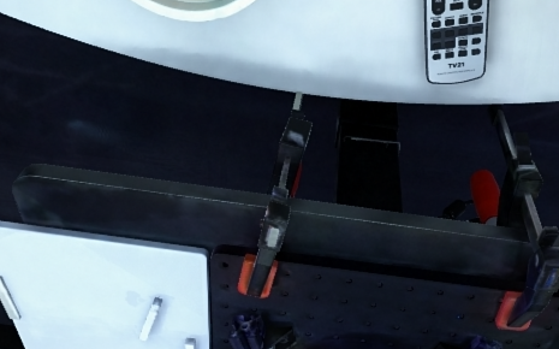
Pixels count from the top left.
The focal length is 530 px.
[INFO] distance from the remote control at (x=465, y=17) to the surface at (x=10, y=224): 395mm
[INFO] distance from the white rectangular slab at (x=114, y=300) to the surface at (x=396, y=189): 298mm
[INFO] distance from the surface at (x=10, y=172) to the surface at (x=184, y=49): 1310mm
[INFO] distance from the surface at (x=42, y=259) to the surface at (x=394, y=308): 298mm
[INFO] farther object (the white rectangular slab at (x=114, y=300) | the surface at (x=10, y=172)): the surface at (x=10, y=172)
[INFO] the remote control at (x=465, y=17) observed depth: 426mm
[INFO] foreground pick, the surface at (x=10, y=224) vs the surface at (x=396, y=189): the surface at (x=10, y=224)
